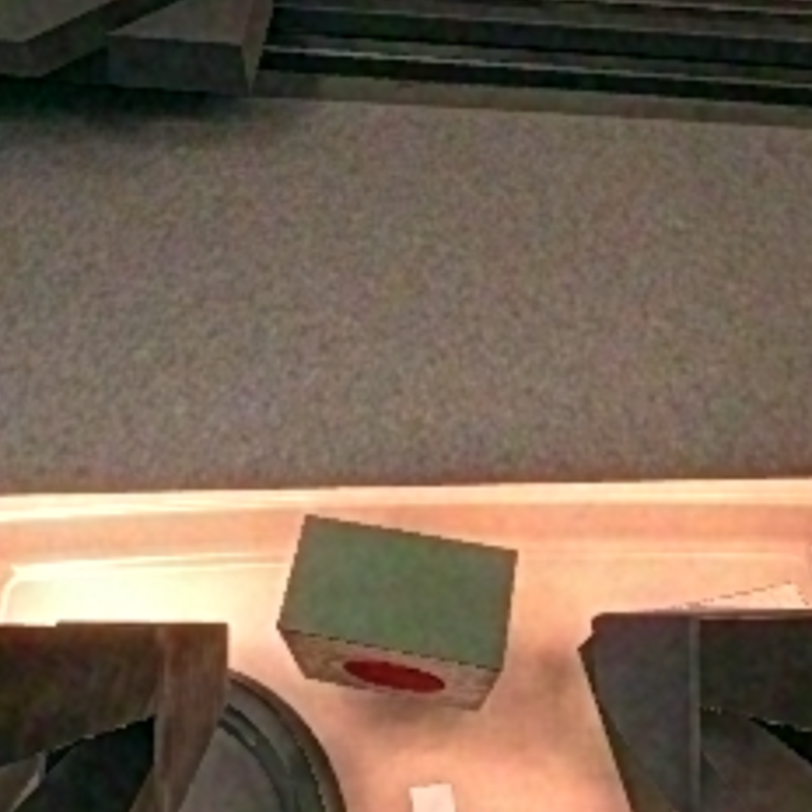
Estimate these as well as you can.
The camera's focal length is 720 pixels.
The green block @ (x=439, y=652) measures 36 mm across.
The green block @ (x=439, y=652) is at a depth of 112 mm.
